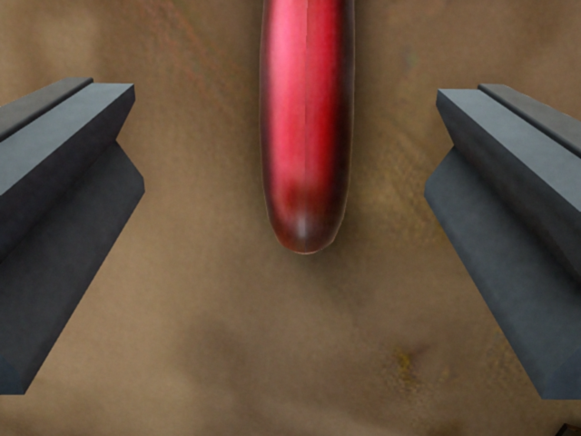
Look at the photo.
Q: The surface at column 338, row 166: less than 20 centimeters from camera? Return JSON.
A: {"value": true}
Q: Say the depth of the surface at column 449, row 238. Measure in cm. Return JSON.
A: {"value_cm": 9.1}
Q: Depth of the surface at column 546, row 268 from the viewer? Measure in cm. Return JSON.
A: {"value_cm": 6.5}
Q: Can you tell how far the surface at column 449, row 214 is from the camera? Measure in cm. Return JSON.
A: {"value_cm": 9.2}
